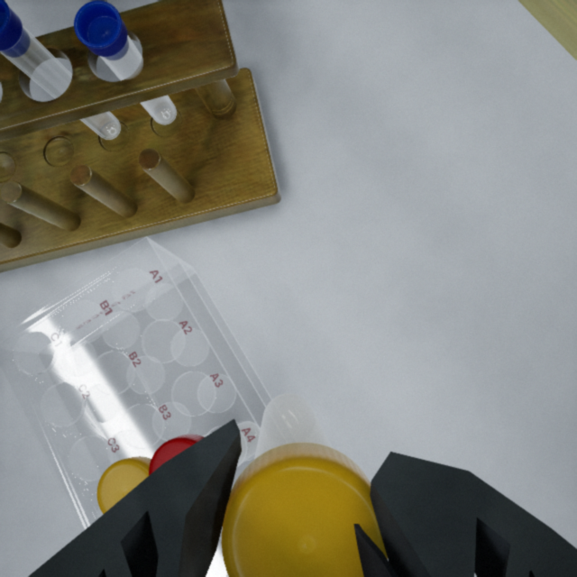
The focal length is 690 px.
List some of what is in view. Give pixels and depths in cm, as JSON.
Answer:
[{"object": "blue capped tube", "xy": [36, 60], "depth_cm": 26.4}]

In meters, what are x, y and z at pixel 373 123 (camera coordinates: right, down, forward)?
(0.043, -0.083, 0.346)

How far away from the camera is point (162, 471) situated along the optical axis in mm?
85

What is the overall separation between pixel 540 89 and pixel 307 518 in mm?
307

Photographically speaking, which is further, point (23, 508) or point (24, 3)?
point (24, 3)

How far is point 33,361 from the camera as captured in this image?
352 mm

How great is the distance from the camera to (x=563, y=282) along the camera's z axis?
0.323m

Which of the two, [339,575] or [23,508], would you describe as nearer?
[339,575]

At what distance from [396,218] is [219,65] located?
0.118 m

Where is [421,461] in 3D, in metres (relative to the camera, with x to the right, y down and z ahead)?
(0.017, 0.022, 0.086)

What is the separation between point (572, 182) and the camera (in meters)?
0.330

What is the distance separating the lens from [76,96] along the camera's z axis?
0.274 metres

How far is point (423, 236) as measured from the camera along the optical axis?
0.335 meters

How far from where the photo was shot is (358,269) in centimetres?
33.7

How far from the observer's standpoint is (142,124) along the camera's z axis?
1.130 feet

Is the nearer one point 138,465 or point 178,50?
point 138,465

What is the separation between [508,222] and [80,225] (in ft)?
0.680

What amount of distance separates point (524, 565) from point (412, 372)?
0.848ft
